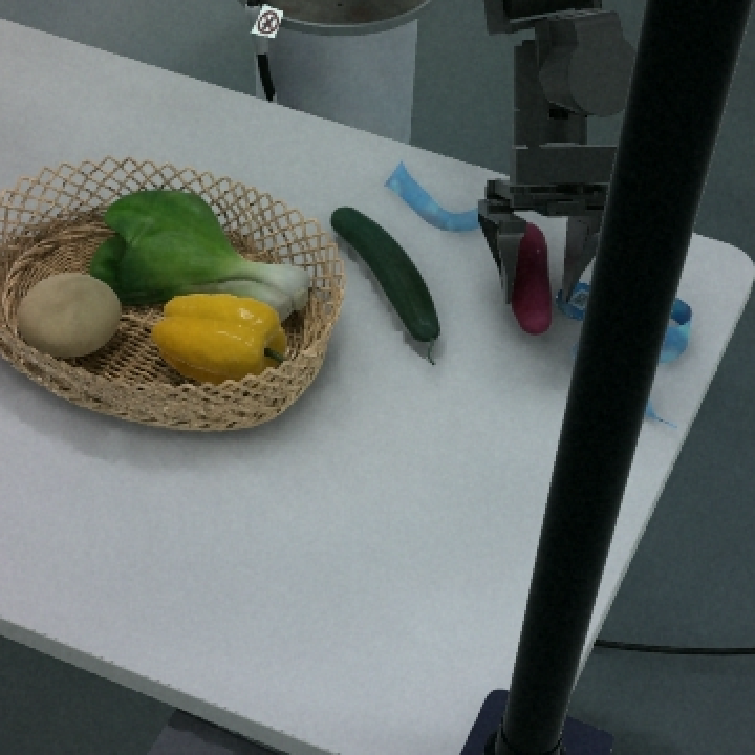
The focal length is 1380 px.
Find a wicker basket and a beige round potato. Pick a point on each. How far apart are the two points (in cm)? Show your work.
Wicker basket: at (114, 374), depth ~ 106.7 cm
Beige round potato: at (51, 315), depth ~ 104.4 cm
Gap in the image plane ~ 6.2 cm
Depth gap = 106.7 - 104.4 = 2.3 cm
Total distance = sqrt(gap in the image plane**2 + depth gap**2) = sqrt(6.2**2 + 2.3**2) = 6.6 cm
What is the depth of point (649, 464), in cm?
103.7
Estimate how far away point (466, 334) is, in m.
1.122
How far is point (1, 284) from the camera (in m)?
1.121
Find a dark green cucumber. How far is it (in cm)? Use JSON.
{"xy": [391, 265], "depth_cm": 112.9}
